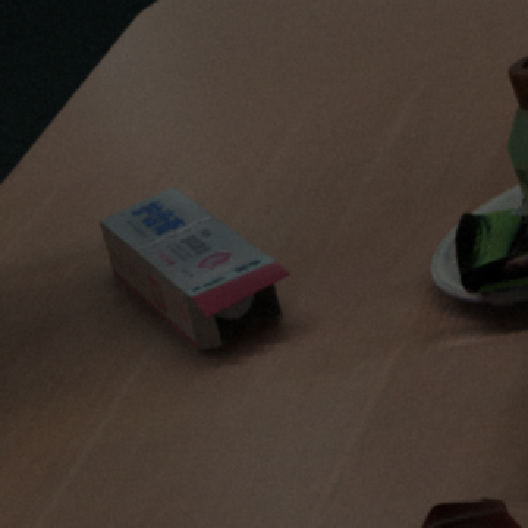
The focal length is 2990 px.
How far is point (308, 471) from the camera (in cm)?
163.6
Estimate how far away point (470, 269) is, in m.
1.76
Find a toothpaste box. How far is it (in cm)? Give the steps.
Position in the image: (187, 267)
Edges: (153, 310), (228, 226)
Size in pixels = √((228 - 153)² + (310 - 226)²) = 113 px
Real size ≈ 7.5 cm
Distance = focal length × real size / size in pixels = 2990 × 7.5 / 113 = 198.5 cm
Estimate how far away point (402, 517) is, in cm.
155.0
